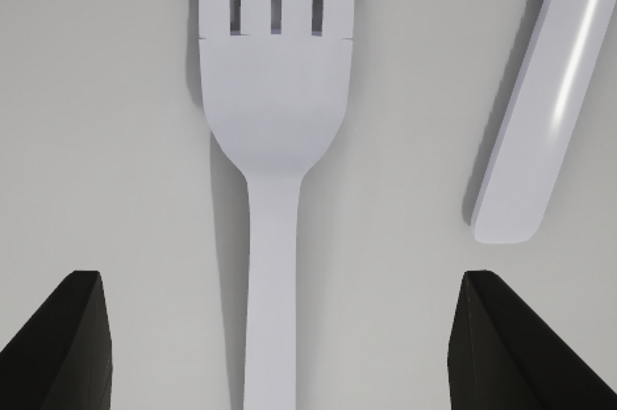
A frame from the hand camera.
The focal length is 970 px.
1. In this image, is the white fork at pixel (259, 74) less than 4.1 centimetres from the tips of the fingers?
no
2. am I lined up on the spot at pixel (258, 360) to within 4.7 centimetres
no
3. Does the extended centerline of the gripper come within 4 centimetres of the spot at pixel (272, 344)?
no
4. Project the fingertip-to-spot at pixel (272, 344) vector onto the approach axis: how long is it?
5.2 centimetres
